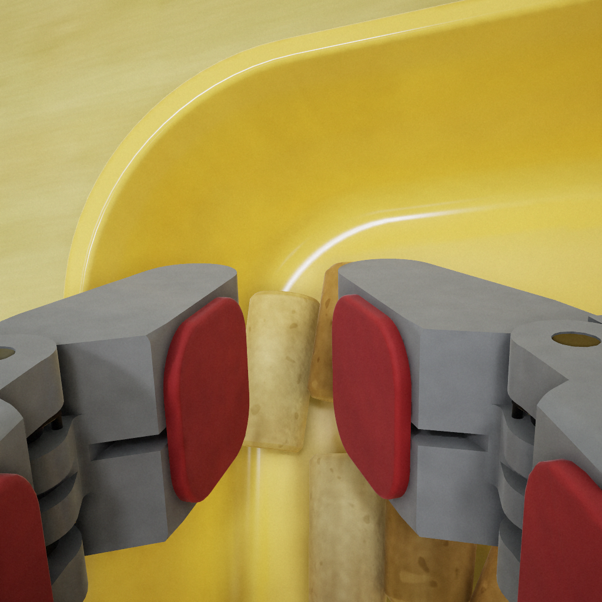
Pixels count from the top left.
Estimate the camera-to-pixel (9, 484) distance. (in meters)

0.07

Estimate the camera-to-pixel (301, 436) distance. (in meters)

0.18

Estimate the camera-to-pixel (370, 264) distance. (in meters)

0.14

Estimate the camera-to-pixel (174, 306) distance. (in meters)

0.11

